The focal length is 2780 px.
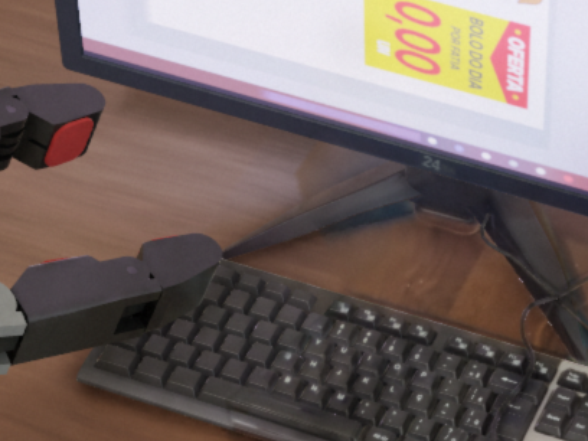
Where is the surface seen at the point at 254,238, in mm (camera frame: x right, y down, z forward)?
(-28, 13, 1932)

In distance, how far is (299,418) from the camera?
1800 mm

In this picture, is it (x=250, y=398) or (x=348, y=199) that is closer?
(x=250, y=398)

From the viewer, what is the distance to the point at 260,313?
1864 millimetres

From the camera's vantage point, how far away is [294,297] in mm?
1873

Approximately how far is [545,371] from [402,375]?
9.3cm

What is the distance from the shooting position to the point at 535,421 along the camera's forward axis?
179.5 centimetres

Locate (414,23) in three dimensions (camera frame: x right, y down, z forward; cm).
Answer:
(7.8, -12.7, 179.3)

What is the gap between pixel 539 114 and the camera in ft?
5.910

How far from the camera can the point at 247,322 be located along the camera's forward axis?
1859mm

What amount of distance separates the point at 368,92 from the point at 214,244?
0.292 metres

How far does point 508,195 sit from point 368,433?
0.764 ft

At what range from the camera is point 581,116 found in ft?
5.861

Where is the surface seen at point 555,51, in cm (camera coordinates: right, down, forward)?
(16.6, -10.7, 175.8)

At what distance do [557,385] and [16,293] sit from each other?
44.8cm

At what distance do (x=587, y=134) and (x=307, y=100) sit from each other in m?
0.202

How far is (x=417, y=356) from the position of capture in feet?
6.005

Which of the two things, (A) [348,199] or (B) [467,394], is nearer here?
(B) [467,394]

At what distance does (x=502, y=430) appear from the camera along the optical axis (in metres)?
1.784

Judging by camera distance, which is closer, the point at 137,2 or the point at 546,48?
the point at 546,48

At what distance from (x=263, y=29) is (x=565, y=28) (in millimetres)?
223
